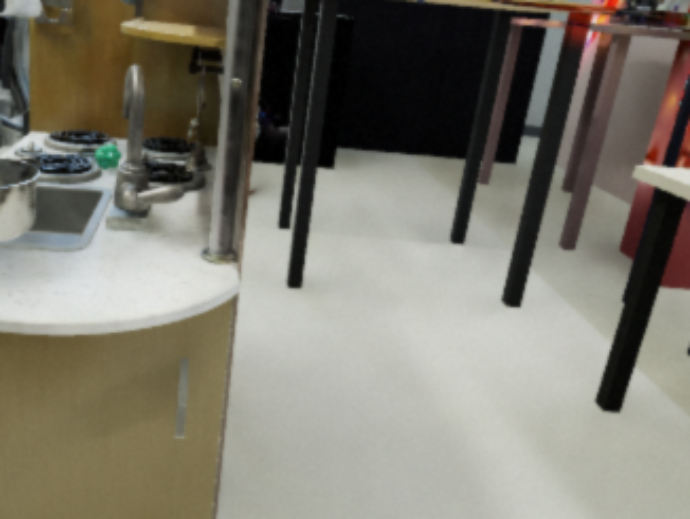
Less than 1 metre from the camera: is that where the tap spout near (132, 111) is?
A) Yes
B) No
=> A
How far away from the viewer does point (464, 513) sit?
A) 0.2 metres
B) 1.3 metres
C) 0.6 metres
D) 0.3 metres
=> B
Could you tell me how far apart point (164, 138) and the tap spout near (132, 111) really are?
A) 0.2 metres
B) 0.5 metres
=> B
How far from point (561, 505) is point (409, 416)?
A) 0.5 metres
B) 0.3 metres
=> B
